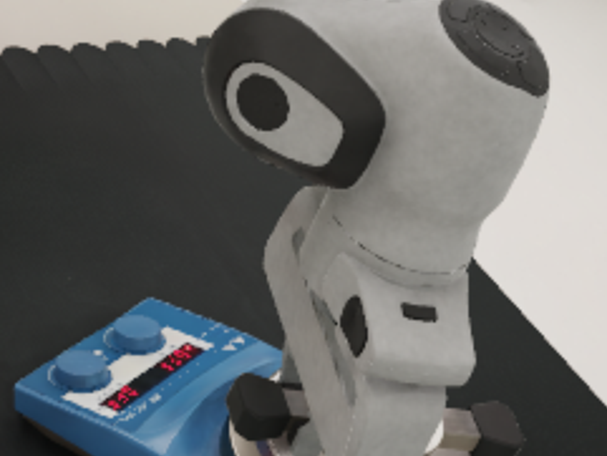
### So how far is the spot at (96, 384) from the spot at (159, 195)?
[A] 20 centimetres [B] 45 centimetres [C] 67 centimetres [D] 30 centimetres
D

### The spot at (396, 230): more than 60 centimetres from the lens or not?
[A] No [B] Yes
B

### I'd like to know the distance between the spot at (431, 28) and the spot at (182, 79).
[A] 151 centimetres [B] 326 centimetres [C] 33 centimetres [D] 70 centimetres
D

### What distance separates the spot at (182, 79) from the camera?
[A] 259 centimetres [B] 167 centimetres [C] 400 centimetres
B

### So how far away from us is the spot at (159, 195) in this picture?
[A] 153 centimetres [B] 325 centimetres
A

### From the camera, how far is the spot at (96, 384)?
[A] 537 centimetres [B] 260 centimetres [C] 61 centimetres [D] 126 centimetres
D

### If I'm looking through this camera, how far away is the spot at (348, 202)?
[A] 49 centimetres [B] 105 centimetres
B

